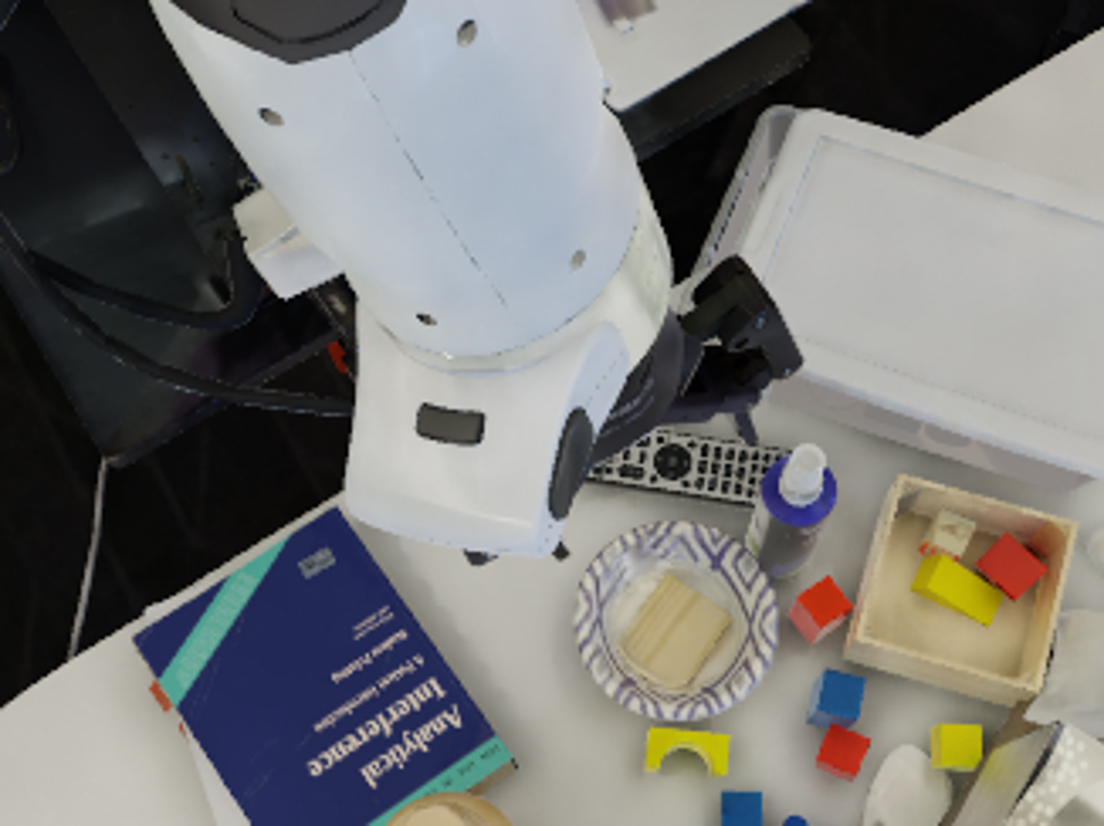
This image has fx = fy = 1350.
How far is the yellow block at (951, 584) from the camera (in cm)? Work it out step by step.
Actual size ≈ 6.6 cm
Edge pixels: (919, 568), (998, 608)
Size in pixels = sqrt((998 - 919)^2 + (608 - 568)^2) = 89 px
Depth = focal length * actual size / size in pixels = 1350 * 6.6 / 89 = 100.1 cm
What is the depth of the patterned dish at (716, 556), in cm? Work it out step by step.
Actual size ≈ 15.0 cm
Edge pixels: (573, 621), (778, 621)
Size in pixels = 778 - 573 = 205 px
Depth = focal length * actual size / size in pixels = 1350 * 15.0 / 205 = 98.8 cm
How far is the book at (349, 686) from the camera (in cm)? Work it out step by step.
Actual size ≈ 17.8 cm
Edge pixels: (220, 776), (426, 633)
Size in pixels = sqrt((426 - 220)^2 + (776 - 633)^2) = 251 px
Depth = focal length * actual size / size in pixels = 1350 * 17.8 / 251 = 95.7 cm
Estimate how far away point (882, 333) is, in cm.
95.6
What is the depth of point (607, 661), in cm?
99.4
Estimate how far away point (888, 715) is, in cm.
99.8
